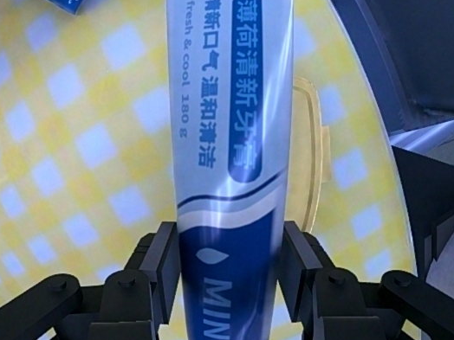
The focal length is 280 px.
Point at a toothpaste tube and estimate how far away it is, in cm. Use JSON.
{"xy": [235, 100], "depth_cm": 8.4}
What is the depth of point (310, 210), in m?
0.135
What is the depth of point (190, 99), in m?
0.089
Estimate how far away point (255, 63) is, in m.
0.082
